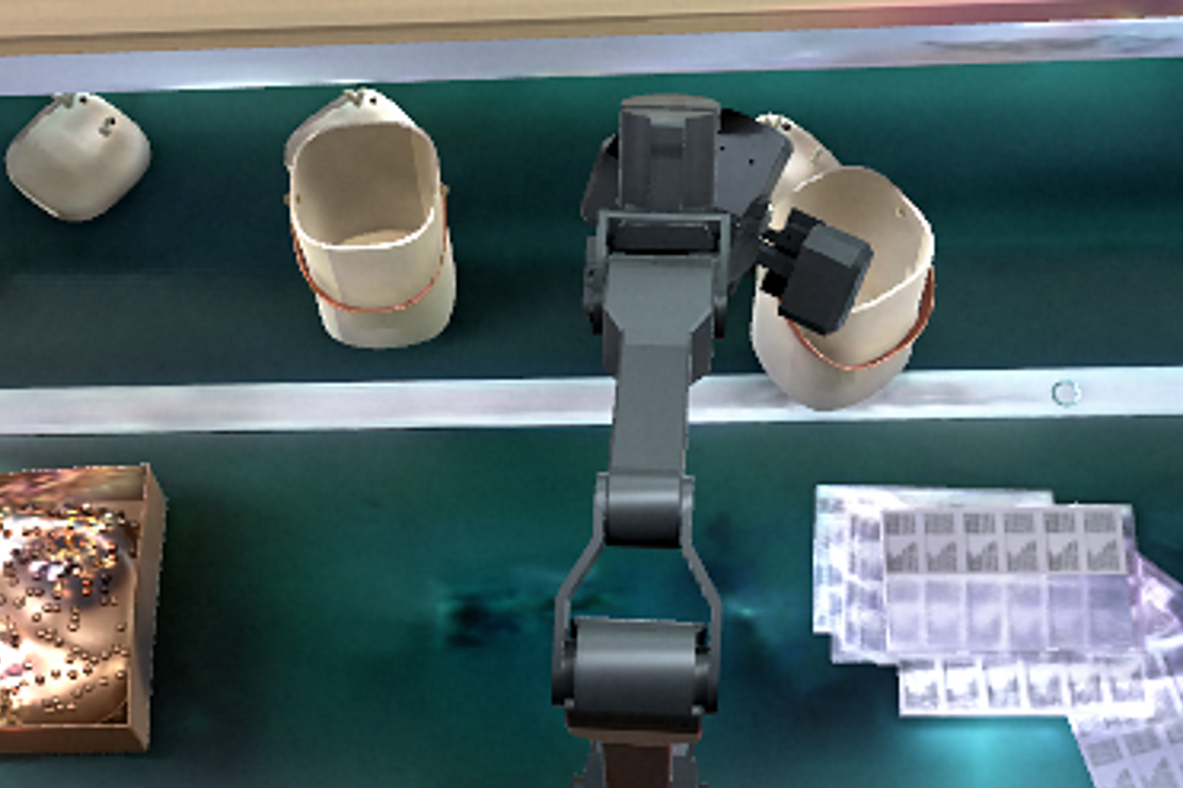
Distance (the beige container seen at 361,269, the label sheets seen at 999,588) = 1.6 ft
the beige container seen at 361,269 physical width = 0.4 ft
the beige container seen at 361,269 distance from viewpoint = 4.9 ft
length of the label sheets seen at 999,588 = 0.5 ft
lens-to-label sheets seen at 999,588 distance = 4.8 ft
